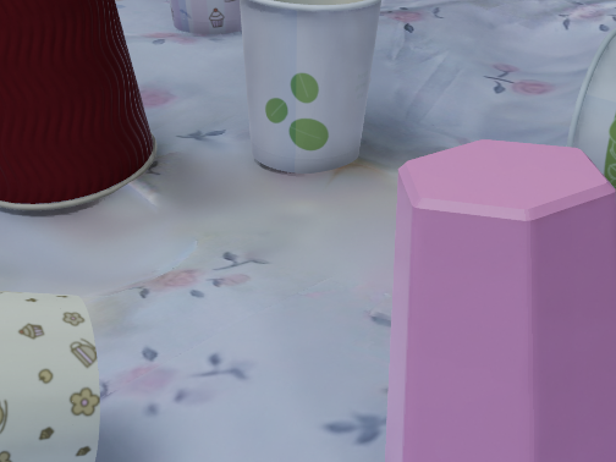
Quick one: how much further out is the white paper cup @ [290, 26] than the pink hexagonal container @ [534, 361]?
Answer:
23.9 centimetres
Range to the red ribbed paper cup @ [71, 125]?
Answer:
54.0 centimetres
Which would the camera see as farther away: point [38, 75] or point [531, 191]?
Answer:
point [38, 75]
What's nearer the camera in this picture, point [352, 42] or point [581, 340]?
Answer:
point [581, 340]
